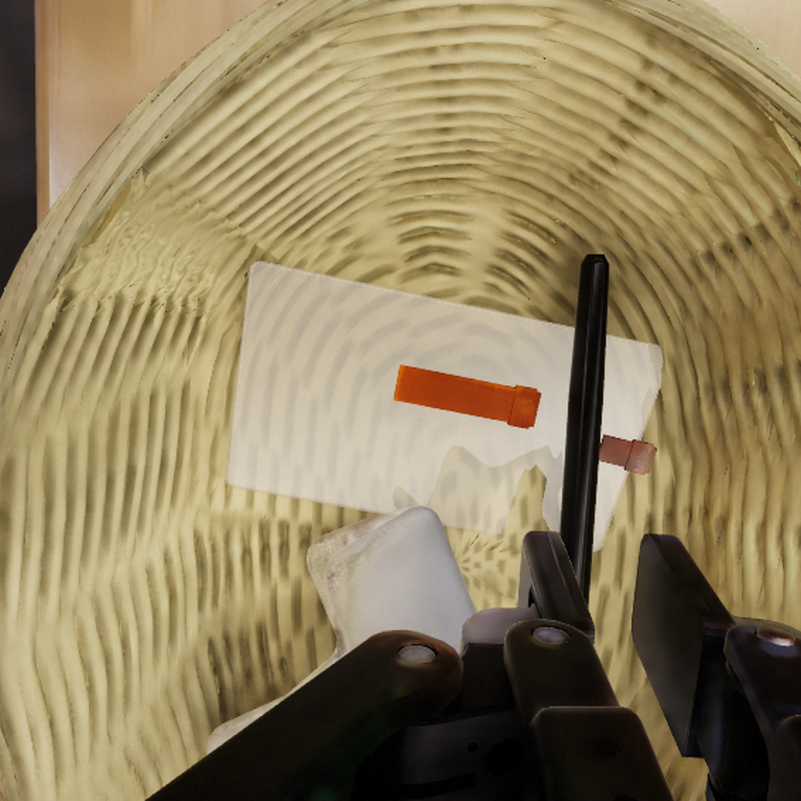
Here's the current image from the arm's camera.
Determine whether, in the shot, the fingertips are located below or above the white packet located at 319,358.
Below.
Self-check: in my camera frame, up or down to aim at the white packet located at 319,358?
Up.
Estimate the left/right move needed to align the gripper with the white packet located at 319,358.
5.4 cm left.
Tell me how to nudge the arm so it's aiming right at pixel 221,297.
7.3 cm left and 5.1 cm up.
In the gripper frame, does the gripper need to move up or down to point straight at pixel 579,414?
Up.
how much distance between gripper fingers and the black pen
2.2 cm.
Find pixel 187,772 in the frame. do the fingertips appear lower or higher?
Higher.
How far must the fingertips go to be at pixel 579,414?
3.6 cm.
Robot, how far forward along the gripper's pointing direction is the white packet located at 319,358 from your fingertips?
3.0 cm.
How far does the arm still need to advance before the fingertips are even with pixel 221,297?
2.6 cm.
